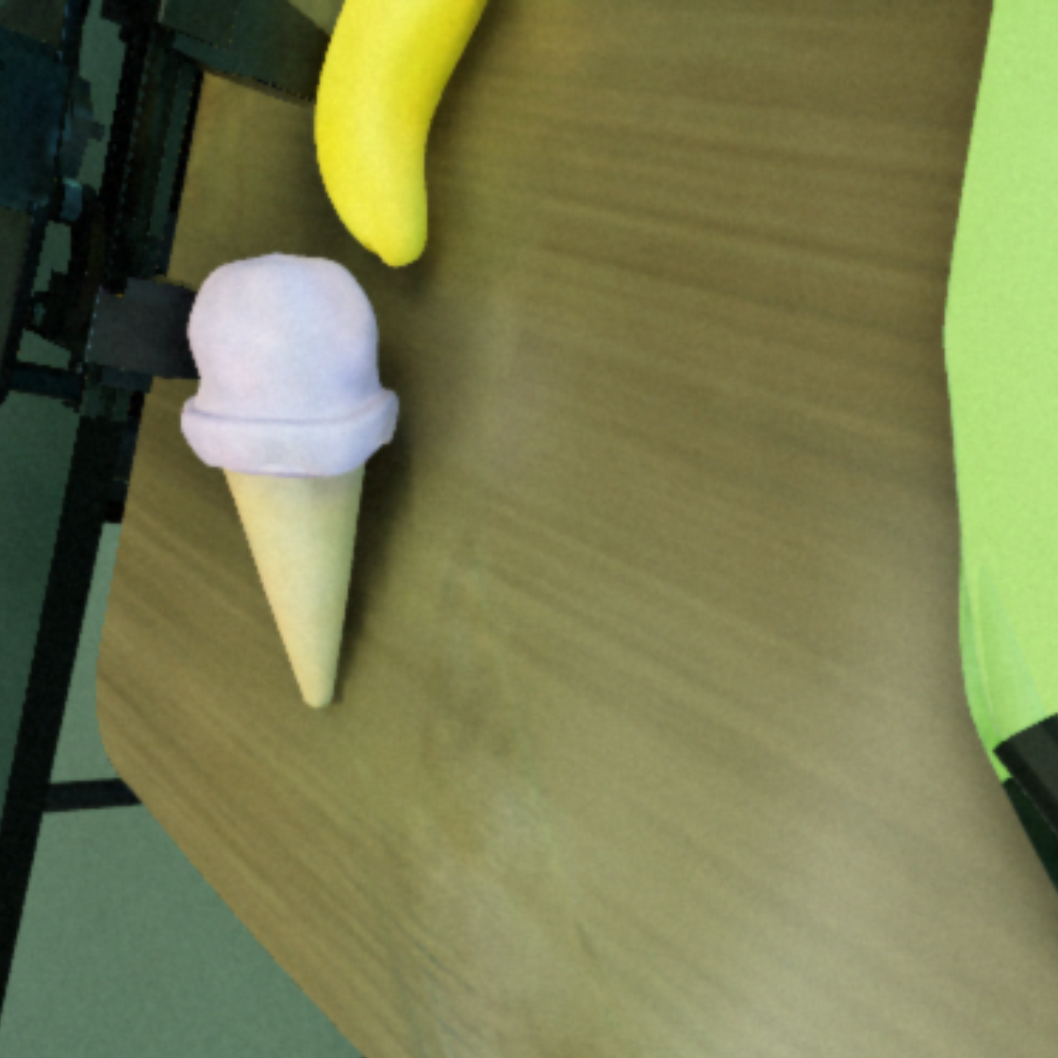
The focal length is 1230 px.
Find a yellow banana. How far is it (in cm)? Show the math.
Pixel: (363, 97)
Endpoints: (316, 102), (426, 130)
Size in pixels = √((426 - 316)² + (130 - 102)²) = 114 px
True size ≈ 2.1 cm
Distance = focal length × true size / size in pixels = 1230 × 2.1 / 114 = 22.7 cm
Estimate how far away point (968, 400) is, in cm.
14.3
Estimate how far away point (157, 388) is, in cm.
32.2
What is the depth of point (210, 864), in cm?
30.4
